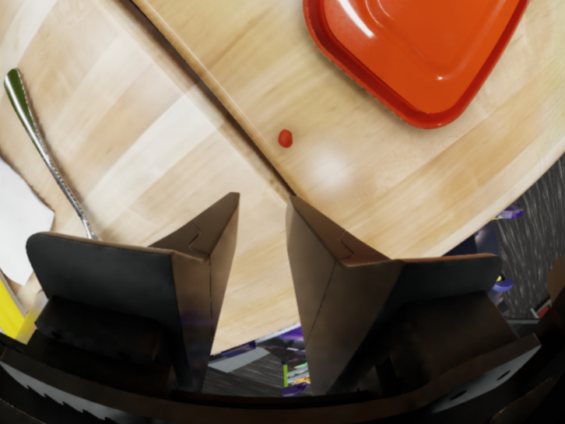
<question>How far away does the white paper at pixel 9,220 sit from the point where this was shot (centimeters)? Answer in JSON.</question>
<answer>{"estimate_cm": 16}</answer>
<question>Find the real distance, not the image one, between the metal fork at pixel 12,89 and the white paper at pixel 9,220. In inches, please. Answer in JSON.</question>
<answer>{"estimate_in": 5}</answer>
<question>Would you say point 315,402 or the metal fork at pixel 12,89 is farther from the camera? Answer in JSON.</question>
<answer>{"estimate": "metal fork at pixel 12,89"}</answer>
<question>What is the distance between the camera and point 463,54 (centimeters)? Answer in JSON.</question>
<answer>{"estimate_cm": 12}</answer>
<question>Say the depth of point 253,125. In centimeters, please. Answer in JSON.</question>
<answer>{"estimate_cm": 15}</answer>
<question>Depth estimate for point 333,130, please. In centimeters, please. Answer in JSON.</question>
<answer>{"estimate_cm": 15}</answer>
